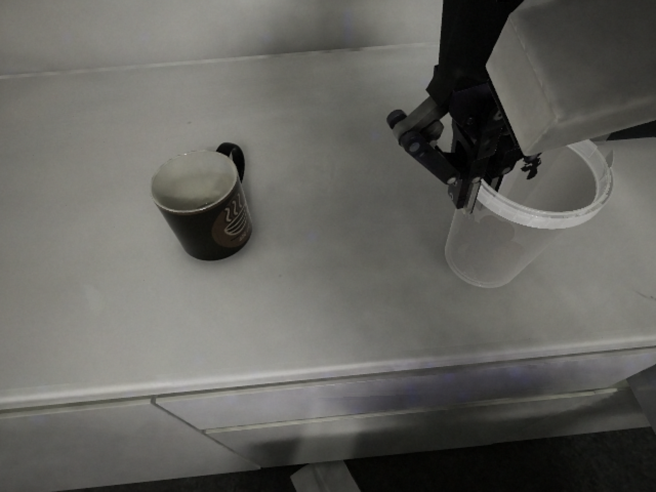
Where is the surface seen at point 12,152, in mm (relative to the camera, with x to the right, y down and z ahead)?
(-468, -139, 566)

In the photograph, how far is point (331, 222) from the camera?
0.47 metres

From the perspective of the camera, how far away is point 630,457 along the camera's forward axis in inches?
42.75

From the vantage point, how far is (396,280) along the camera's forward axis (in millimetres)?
420

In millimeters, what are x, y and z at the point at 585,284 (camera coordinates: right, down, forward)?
(277, 41, 409)

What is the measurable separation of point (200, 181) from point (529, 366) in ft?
1.42

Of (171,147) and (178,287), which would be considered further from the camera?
(171,147)

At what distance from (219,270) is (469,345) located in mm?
279

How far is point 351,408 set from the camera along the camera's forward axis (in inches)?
20.49

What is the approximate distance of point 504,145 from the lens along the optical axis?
23.5 centimetres

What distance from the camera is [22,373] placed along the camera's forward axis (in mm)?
373

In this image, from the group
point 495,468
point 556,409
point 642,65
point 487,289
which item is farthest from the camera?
point 495,468

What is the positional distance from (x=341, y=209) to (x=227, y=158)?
153mm

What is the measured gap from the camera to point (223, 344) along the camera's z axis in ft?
1.26

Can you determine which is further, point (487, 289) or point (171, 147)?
point (171, 147)

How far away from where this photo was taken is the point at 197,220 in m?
0.38

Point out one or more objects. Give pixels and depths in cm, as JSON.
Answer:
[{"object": "cup", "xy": [183, 186], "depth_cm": 44.0}]

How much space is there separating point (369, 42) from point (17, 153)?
1.961 ft
